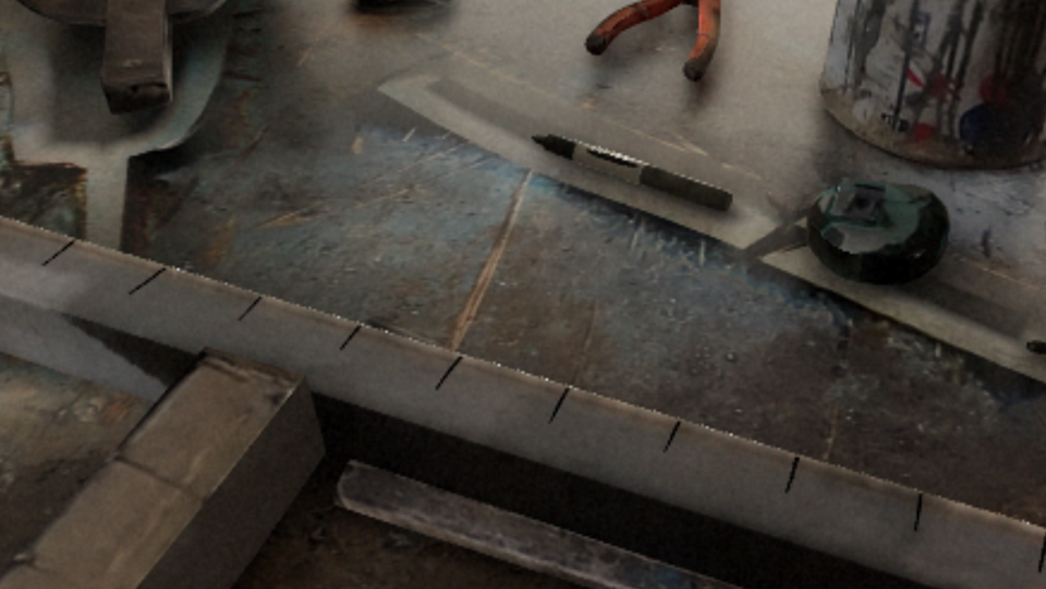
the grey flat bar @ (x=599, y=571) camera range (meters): 0.445
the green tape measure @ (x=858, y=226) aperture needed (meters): 0.081
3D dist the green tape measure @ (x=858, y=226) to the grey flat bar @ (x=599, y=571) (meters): 0.262
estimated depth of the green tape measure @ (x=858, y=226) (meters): 0.594
